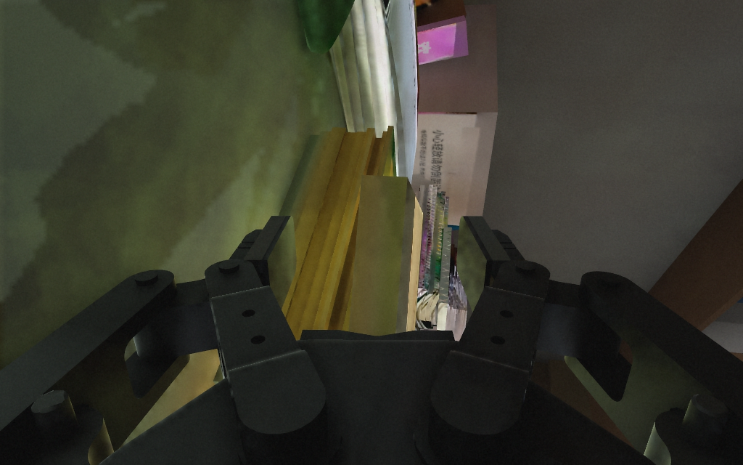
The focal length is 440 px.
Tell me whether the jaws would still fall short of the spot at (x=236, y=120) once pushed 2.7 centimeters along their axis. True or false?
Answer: true
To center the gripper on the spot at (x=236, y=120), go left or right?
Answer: That's left.
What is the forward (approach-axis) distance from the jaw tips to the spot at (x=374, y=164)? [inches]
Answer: Approximately 4.7 inches.
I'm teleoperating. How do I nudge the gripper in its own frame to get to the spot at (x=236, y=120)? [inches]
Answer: It's 2.3 inches left, 1.4 inches up and 1.9 inches forward in the gripper's frame.
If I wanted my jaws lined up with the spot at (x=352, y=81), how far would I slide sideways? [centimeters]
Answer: Estimate: 1.9 centimeters left.
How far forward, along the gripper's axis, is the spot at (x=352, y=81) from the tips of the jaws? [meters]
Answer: 0.234 meters along the approach axis.
